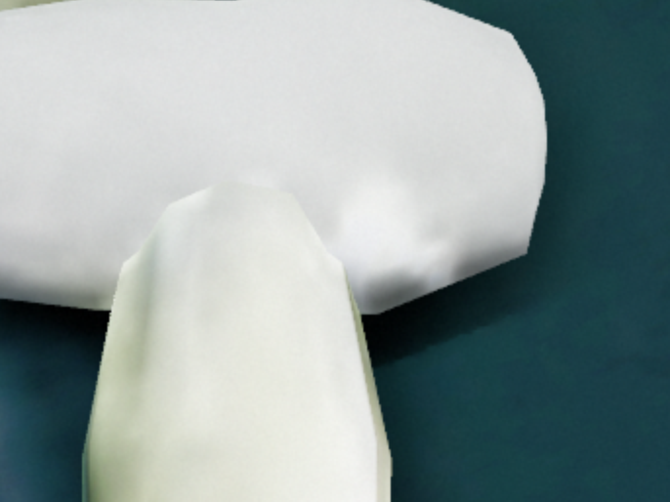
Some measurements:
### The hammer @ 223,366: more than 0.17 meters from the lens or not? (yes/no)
no

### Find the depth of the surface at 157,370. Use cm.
8.9 centimeters

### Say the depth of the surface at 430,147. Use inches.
3.8 inches

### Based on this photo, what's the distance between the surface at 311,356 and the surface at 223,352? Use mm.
8 millimeters

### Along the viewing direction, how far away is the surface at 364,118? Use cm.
9.5 centimeters

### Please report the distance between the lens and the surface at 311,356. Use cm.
9.1 centimeters

